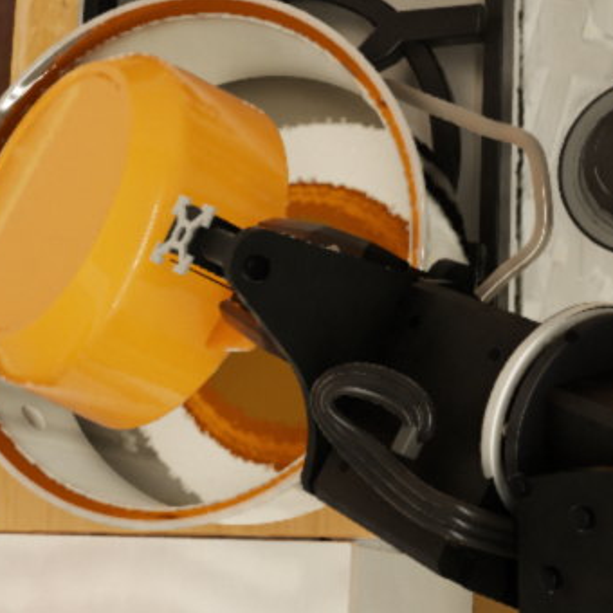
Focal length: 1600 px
> Compute the depth of pixel 210,130 in camera coordinates. In inches, please. No need to be exact.
15 in
> Depth-wise, pixel 89,83 or pixel 442,359: which comes first?
Pixel 442,359
> closer one? pixel 439,311 / pixel 2,42
Pixel 439,311
